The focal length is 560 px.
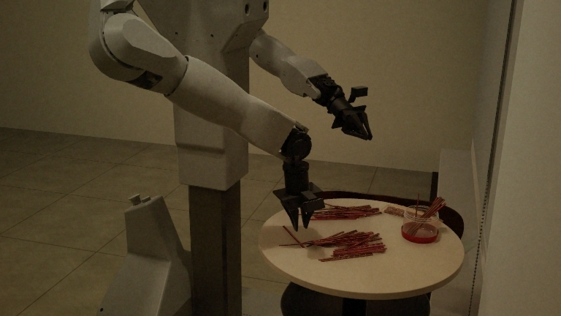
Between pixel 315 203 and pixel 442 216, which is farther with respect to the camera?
pixel 442 216

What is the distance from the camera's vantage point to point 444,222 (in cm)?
176.5

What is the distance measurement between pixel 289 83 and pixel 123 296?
0.832 m

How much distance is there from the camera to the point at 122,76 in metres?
1.061

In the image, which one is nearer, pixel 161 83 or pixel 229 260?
pixel 161 83

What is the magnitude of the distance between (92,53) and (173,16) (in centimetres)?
46.7

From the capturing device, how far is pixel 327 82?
5.430ft

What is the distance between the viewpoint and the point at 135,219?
1.788m

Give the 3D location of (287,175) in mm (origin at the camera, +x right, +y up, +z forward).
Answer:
(16, -41, 1299)

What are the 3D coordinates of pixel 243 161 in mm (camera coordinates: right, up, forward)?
(-110, -10, 1681)

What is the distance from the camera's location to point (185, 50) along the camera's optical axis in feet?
4.885

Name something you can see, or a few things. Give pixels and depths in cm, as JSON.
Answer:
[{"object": "clear container", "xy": [416, 229], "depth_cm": 136.4}]

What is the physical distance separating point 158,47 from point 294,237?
0.587 metres

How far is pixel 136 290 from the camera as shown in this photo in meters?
1.746

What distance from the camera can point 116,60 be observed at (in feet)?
3.364

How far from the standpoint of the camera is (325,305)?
1.620 m

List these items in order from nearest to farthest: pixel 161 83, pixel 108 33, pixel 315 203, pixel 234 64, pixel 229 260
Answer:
1. pixel 108 33
2. pixel 161 83
3. pixel 315 203
4. pixel 234 64
5. pixel 229 260

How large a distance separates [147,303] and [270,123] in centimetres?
81.6
